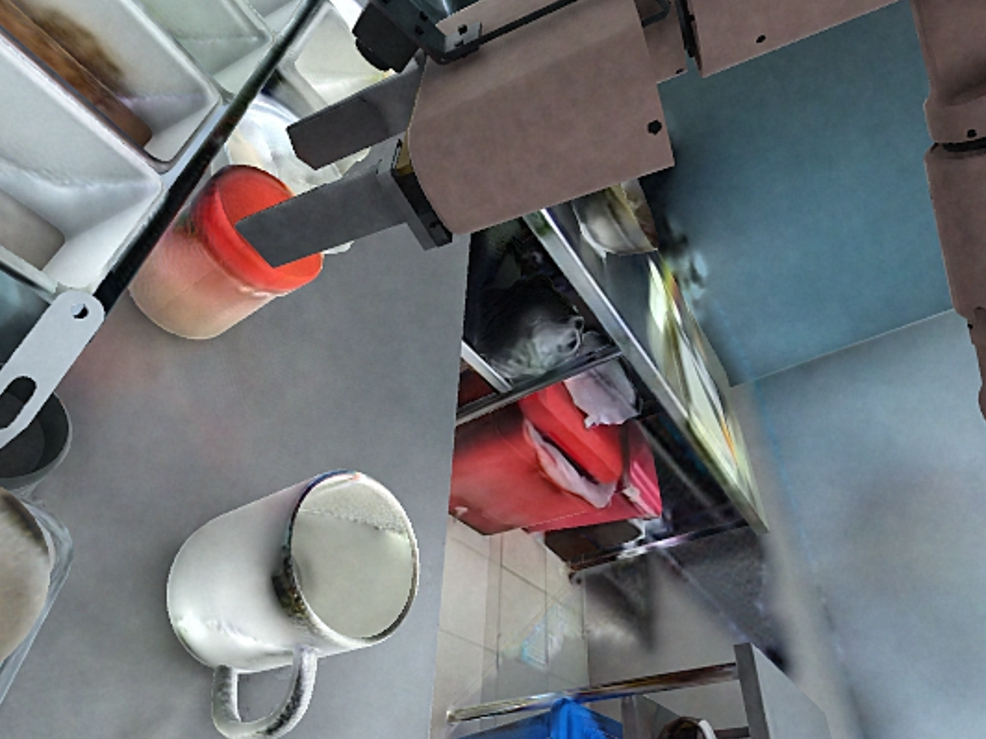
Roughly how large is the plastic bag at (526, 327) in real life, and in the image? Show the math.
Real size ≈ 26.2 cm
Edges: (474, 345), (577, 310)
Apparent size = sqrt((577 - 474)^2 + (345 - 310)^2) = 109 px
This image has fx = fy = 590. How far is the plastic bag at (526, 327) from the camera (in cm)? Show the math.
Distance from the camera = focal length * real size / apparent size = 590 * 26.2 / 109 = 141.8 cm
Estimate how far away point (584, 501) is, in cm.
182.4
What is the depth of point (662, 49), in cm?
24.3
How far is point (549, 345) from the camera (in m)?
1.406
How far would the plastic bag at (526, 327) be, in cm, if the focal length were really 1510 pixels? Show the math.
Distance from the camera = focal length * real size / apparent size = 1510 * 26.2 / 109 = 363.0 cm
